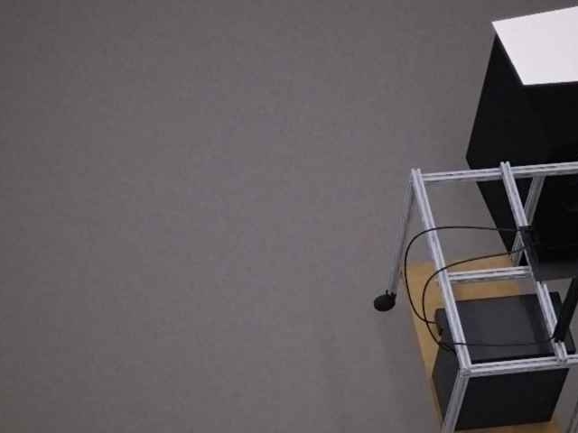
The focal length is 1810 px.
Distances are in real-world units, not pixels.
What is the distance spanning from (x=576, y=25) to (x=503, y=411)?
1033mm

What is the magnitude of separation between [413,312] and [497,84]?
0.638 m

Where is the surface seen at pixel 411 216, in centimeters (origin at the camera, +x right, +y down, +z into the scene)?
(28.5, 0.1, 421.6)

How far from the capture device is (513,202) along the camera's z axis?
13.344 ft

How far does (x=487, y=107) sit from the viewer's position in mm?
4619

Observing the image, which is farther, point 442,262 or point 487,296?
point 487,296

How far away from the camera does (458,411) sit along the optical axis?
3.925m

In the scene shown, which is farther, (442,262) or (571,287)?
(442,262)

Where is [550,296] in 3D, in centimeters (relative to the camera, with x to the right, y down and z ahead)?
(57.9, 17.7, 400.1)

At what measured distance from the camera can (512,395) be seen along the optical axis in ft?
13.214

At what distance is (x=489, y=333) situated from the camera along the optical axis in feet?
12.885

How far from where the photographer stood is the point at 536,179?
164.67 inches

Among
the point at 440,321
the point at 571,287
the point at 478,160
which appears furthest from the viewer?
the point at 478,160

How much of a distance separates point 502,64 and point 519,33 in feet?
0.286

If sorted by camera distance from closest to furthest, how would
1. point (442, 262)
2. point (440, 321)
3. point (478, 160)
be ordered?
1. point (442, 262)
2. point (440, 321)
3. point (478, 160)

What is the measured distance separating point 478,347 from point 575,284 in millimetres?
323

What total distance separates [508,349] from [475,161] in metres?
0.974

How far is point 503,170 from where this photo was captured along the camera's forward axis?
4.124m

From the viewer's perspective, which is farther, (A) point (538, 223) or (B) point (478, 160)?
(B) point (478, 160)

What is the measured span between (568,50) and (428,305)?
721 mm

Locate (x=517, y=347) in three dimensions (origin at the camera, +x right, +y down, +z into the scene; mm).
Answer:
(493, 284, 3910)

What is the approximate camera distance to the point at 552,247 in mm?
3919

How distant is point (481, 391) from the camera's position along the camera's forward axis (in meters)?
3.993
